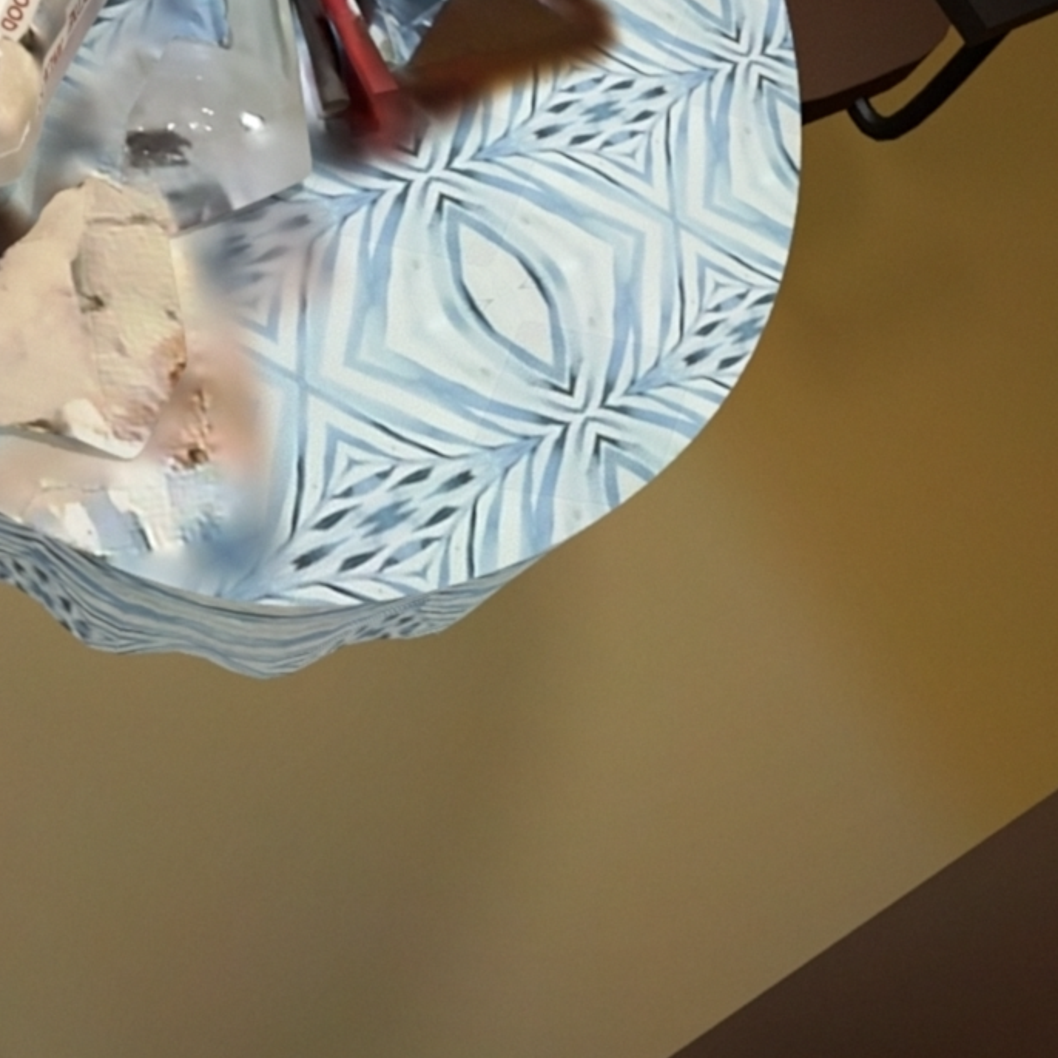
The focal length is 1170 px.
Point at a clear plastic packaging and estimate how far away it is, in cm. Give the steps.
Pixel: (182, 134)
Edges: (138, 94), (300, 75)
Apparent span = √((300 − 138)² + (94 − 75)²) = 163 px
Real span ≈ 8.9 cm
Depth = focal length × real span / apparent span = 1170 × 8.9 / 163 = 63.9 cm
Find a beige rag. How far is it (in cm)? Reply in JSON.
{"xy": [97, 381], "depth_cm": 57.1}
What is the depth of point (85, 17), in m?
0.603
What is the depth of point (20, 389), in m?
0.558
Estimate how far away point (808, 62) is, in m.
1.268
